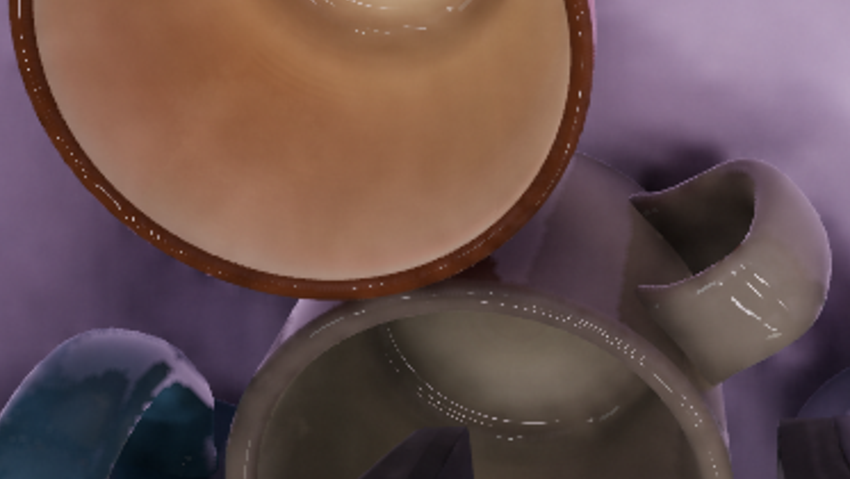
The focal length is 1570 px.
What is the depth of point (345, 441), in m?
0.24
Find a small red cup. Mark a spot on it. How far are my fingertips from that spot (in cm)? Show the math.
Where the fingertips would meet: at (621, 381), depth ≈ 14.3 cm
Small red cup: at (397, 10), depth ≈ 22.5 cm
Forward = object depth − fingertip depth = 22.5 − 14.3 = 8.2 cm
Right of the fingertips ≈ -3.3 cm
Down from the fingertips ≈ -4.3 cm
Total distance = √(forward² + right² + down²) = √(8.2² + (-3.3)² + (-4.3)²) = 9.8 cm
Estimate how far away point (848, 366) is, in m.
0.26
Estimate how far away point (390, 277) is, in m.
0.19
